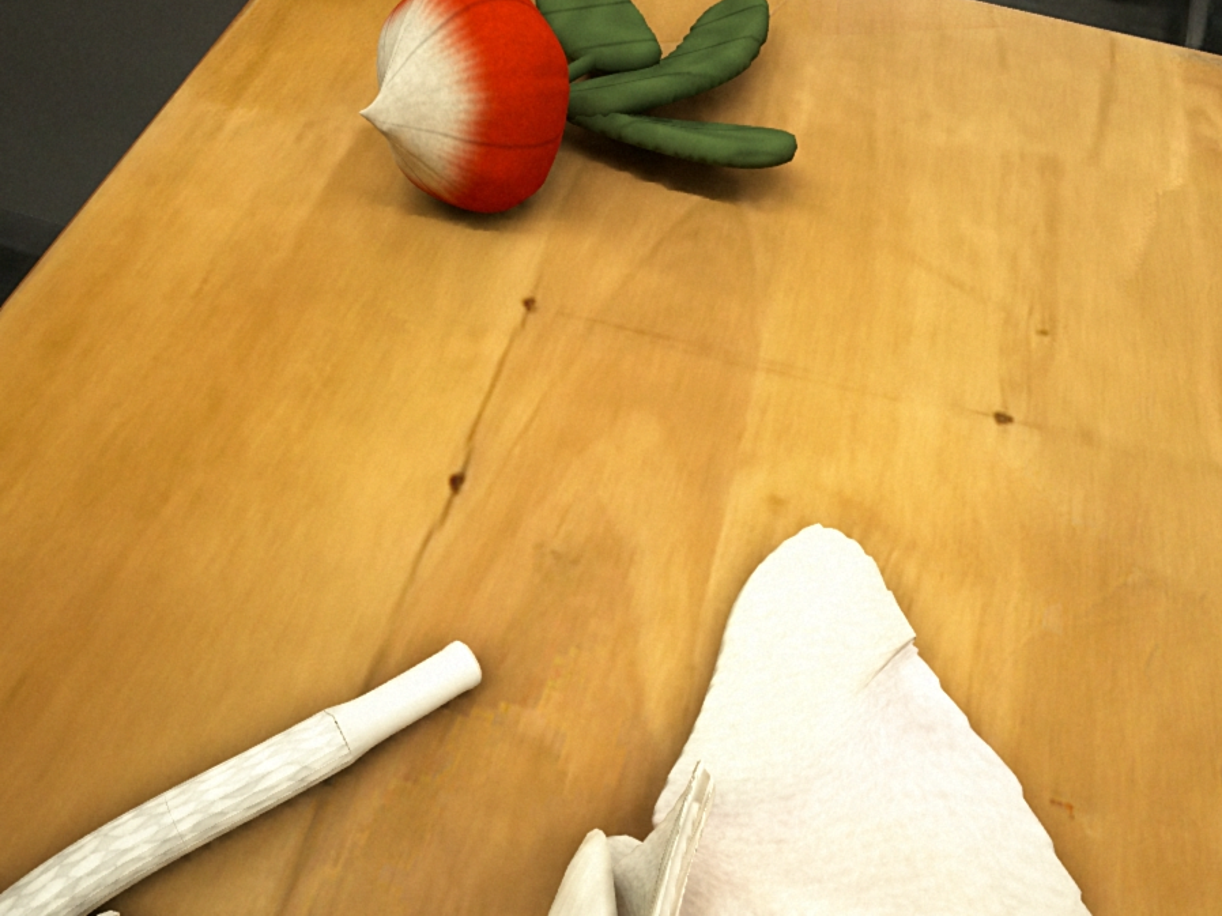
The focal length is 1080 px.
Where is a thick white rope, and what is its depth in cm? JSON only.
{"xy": [180, 815], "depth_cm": 22.6}
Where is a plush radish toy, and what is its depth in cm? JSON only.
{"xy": [457, 112], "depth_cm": 31.3}
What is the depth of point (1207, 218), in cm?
40.5
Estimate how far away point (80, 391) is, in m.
0.299
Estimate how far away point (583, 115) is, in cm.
36.4
